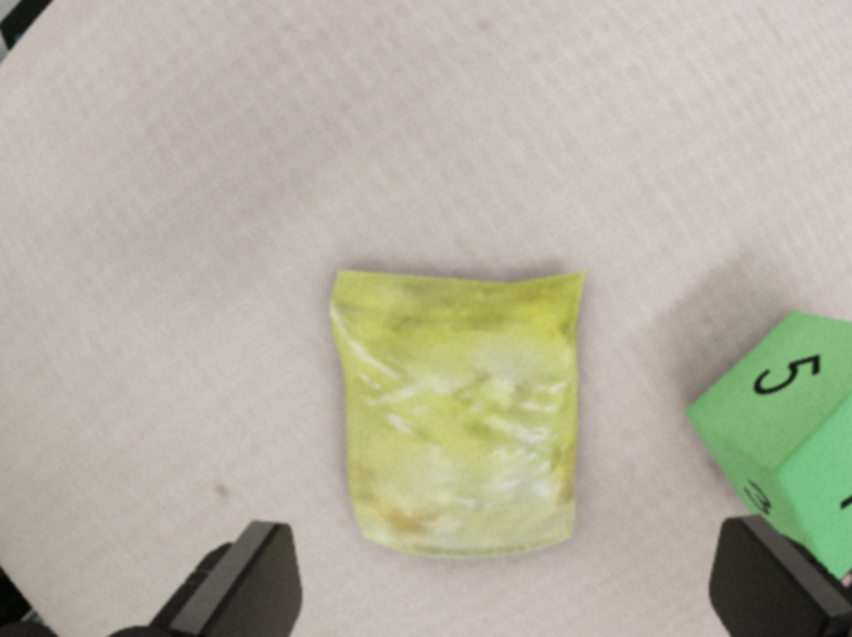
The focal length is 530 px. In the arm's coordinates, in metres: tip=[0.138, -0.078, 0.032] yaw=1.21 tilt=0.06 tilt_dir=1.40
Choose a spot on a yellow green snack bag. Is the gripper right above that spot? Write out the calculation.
Yellow green snack bag: pixel (499, 374)
Where the gripper would land: (482, 433)
Error right in the image ~ 0.006 m
Error up in the image ~ 0.019 m
Image right, in the arm's axes = (cos(yaw), sin(yaw)) = (cos(1.21), sin(1.21)) = (0.353, 0.936)
Image up, in the arm's axes = (-sin(yaw), cos(yaw)) = (-0.936, 0.353)
Move = error right * image right + error up * image up = 0.006 * (0.353, 0.936) + 0.019 * (-0.936, 0.353) = (-0.016, 0.012) m
Goal = tip + move = (0.138, -0.078) + (-0.016, 0.012) = (0.122, -0.066) m
Length of the move = sqrt((-0.016)**2 + 0.012**2) = 0.02000 m
Lined up (within 0.02 m)? 0.02000 >= 0.02, so no
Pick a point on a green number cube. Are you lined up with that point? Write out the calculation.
Green number cube: pixel (823, 383)
Where the gripper would land: (482, 433)
Error right in the image ~ 0.112 m
Error up in the image ~ 0.021 m
Image right, in the arm's axes = (cos(yaw), sin(yaw)) = (cos(1.21), sin(1.21)) = (0.353, 0.936)
Image up, in the arm's axes = (-sin(yaw), cos(yaw)) = (-0.936, 0.353)
Move = error right * image right + error up * image up = 0.112 * (0.353, 0.936) + 0.021 * (-0.936, 0.353) = (0.020, 0.112) m
Goal = tip + move = (0.138, -0.078) + (0.020, 0.112) = (0.158, 0.034) m
Length of the move = sqrt(0.020**2 + 0.112**2) = 0.114 m
Lined up (within 0.02 m)? 0.114 >= 0.02, so no
